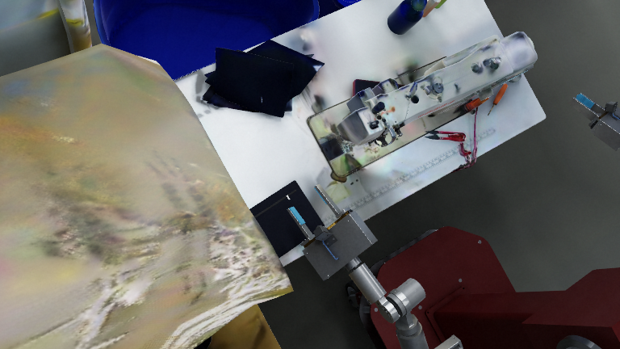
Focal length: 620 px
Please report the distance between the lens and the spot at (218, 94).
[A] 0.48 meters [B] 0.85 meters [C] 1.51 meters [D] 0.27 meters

[C] 1.51 meters

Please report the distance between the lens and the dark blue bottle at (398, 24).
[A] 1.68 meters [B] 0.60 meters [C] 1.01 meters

[A] 1.68 meters

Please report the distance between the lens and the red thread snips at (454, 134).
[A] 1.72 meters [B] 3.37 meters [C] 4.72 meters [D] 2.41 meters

[A] 1.72 meters

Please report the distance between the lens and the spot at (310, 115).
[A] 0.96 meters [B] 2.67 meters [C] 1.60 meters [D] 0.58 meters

[C] 1.60 meters

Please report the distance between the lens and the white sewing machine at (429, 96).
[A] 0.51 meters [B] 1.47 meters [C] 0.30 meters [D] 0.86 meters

[B] 1.47 meters

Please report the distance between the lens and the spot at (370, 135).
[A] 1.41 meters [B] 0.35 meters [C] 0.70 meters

[A] 1.41 meters

